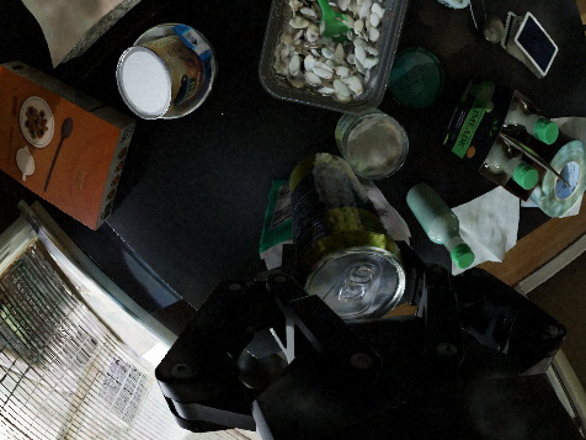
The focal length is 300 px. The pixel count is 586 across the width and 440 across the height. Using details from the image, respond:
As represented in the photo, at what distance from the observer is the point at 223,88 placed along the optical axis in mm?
356

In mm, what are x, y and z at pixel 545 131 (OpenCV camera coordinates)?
(259, -87, 213)

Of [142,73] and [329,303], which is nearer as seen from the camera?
[329,303]

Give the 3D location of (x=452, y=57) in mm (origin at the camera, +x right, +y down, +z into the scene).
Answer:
(224, -224, 326)

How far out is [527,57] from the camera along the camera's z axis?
29.7 centimetres

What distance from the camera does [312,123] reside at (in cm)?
38.4

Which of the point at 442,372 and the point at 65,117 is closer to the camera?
the point at 442,372

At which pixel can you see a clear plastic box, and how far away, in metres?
[384,65], 0.287 metres

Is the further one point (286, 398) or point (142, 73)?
point (142, 73)

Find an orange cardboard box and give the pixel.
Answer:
(53, 117)

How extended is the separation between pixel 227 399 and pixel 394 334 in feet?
0.184

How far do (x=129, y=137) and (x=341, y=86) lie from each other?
30.6cm

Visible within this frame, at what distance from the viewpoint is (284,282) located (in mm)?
118

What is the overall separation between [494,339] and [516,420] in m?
0.087

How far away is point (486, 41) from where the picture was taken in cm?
30.7

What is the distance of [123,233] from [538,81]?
77.3 cm

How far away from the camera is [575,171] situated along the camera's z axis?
1.214 feet

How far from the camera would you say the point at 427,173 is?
1.379 feet

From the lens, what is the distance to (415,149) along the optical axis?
0.401 m
